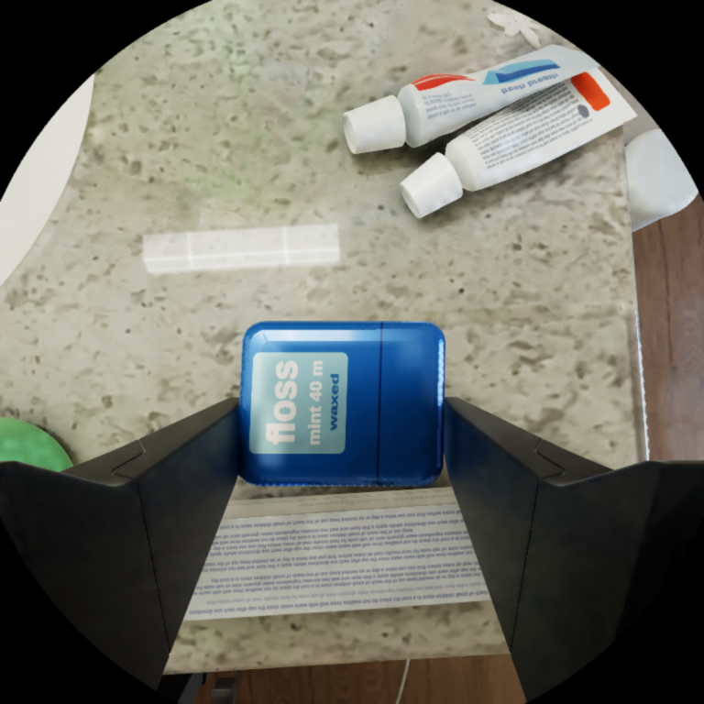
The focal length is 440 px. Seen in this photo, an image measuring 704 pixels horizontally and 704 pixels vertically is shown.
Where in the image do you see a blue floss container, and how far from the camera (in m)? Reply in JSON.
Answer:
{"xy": [336, 382], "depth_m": 0.107}

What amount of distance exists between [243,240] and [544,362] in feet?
0.45

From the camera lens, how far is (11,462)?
4.6 centimetres

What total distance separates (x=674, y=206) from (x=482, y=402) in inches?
28.56

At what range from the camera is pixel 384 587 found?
152 millimetres

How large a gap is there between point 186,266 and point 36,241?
65 mm

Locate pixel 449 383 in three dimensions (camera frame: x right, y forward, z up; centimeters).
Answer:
(4.1, 18.4, -1.3)

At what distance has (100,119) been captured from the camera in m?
0.19

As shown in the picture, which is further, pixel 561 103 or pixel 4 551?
pixel 561 103

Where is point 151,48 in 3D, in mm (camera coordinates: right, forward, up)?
(-86, 188, 130)

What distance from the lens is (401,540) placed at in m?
0.15

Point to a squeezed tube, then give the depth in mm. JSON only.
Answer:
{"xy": [455, 106], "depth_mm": 166}

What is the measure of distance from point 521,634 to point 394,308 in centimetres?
12.9

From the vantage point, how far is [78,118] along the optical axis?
0.31 meters

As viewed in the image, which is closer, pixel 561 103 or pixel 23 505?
pixel 23 505

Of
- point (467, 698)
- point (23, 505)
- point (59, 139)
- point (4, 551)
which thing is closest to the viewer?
point (4, 551)

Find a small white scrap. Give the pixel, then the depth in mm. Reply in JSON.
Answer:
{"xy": [521, 23], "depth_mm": 186}

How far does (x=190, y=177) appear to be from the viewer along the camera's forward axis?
18.7 centimetres

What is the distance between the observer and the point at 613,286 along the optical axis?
186 mm

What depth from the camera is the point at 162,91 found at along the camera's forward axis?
0.616 ft
